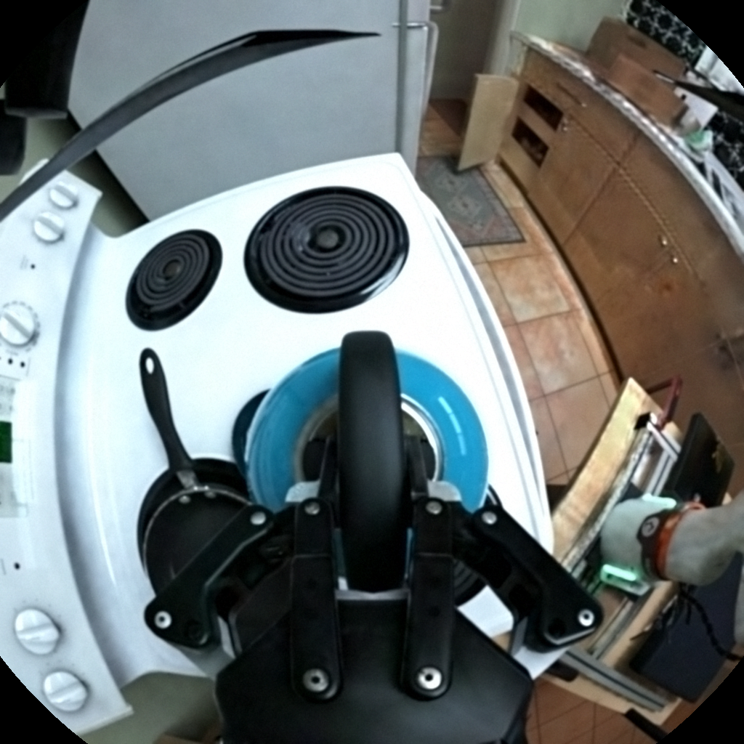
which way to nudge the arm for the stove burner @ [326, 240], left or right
Left.
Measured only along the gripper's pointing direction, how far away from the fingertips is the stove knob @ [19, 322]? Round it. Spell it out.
Four inches.
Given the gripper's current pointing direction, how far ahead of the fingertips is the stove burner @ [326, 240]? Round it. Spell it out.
Fourteen inches.
